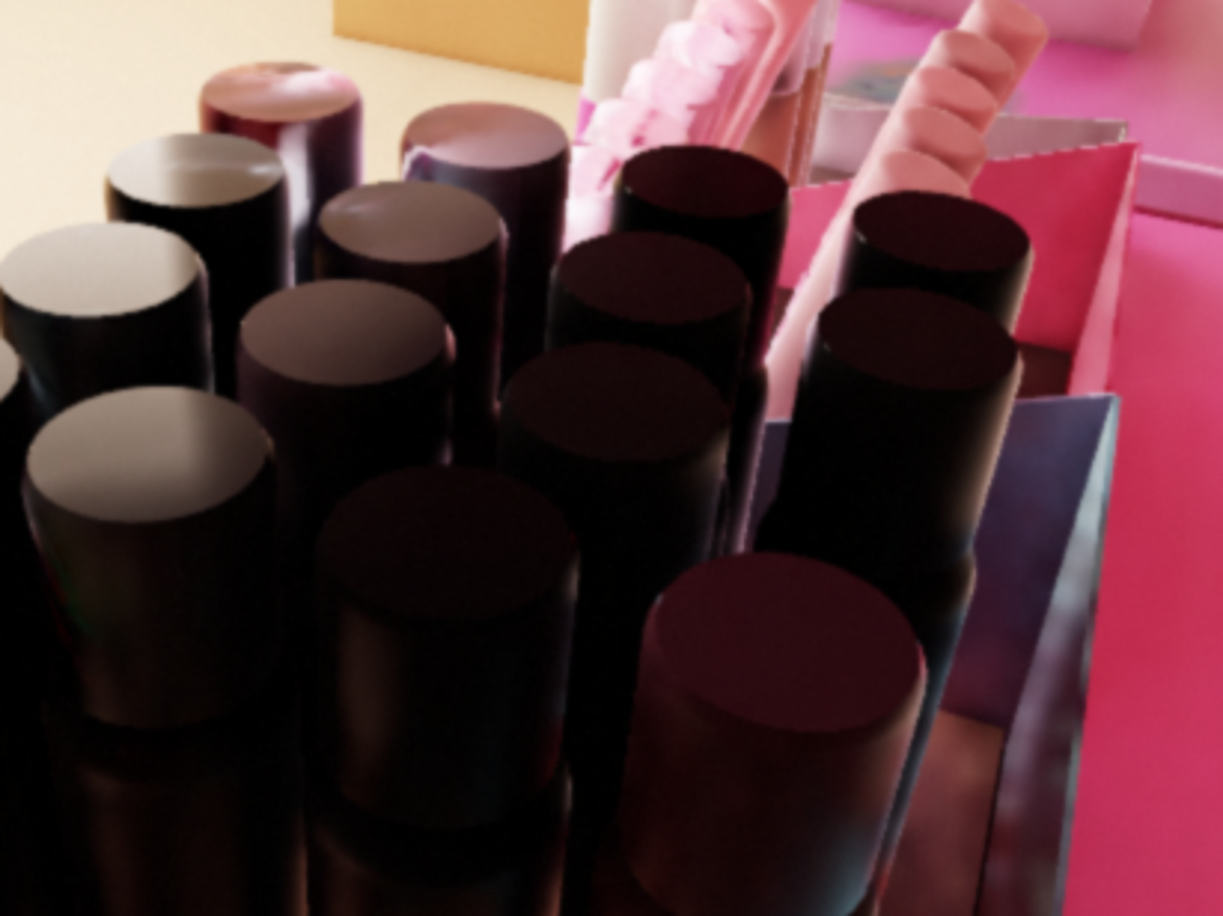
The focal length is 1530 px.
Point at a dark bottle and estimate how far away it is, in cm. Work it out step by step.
Position in the image: (769, 694)
Edges: (625, 769), (886, 824)
Span in pixels = sqrt((886 - 625)^2 + (824 - 769)^2) = 267 px
Physical span: about 2.9 cm
Depth = focal length * physical span / span in pixels = 1530 * 2.9 / 267 = 16.6 cm
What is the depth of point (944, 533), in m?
0.218
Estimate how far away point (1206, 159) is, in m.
0.603
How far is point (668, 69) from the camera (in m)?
0.359
